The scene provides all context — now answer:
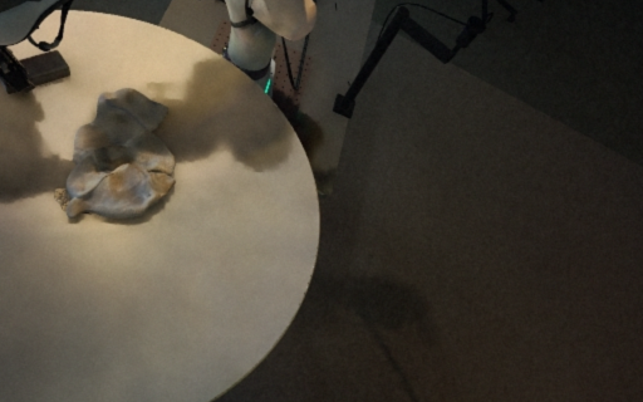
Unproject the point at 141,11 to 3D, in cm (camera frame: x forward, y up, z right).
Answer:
(256.4, 98.3, -93.9)

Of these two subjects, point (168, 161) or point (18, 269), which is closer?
point (18, 269)

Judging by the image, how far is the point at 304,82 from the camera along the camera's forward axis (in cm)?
151.3

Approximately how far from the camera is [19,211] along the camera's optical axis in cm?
88.3

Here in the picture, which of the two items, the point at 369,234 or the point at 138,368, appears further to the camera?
the point at 369,234

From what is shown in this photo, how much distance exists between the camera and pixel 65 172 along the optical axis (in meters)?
0.943

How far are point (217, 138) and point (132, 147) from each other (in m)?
0.192

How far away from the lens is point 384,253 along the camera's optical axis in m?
2.422

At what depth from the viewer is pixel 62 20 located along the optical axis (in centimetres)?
74.8

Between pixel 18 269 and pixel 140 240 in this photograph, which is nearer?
pixel 18 269

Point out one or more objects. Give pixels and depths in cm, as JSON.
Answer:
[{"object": "crumpled towel", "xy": [106, 170], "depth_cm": 94.8}]

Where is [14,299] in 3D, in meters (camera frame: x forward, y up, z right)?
(0.818, -0.167, -0.521)

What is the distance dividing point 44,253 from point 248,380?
1.249 m

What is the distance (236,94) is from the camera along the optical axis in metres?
1.164

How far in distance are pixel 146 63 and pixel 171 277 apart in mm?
509

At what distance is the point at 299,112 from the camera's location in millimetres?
1471

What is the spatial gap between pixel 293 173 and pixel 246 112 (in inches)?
7.34

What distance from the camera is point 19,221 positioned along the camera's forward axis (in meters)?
0.875
